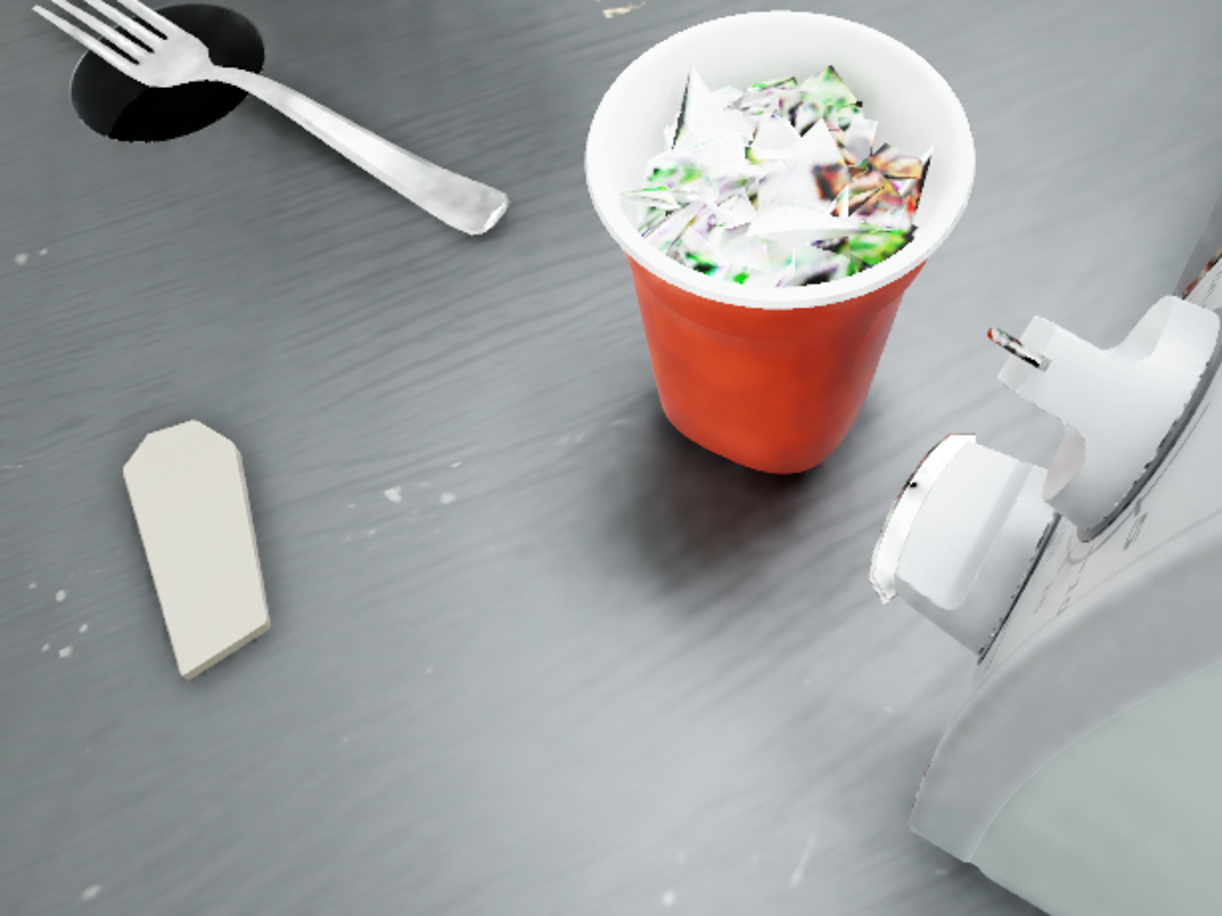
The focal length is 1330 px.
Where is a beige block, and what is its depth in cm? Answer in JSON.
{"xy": [211, 565], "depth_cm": 32.5}
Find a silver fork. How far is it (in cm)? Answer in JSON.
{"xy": [483, 209], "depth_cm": 38.7}
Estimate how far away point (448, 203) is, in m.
0.391
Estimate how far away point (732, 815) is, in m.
0.288
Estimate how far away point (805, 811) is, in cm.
28.8
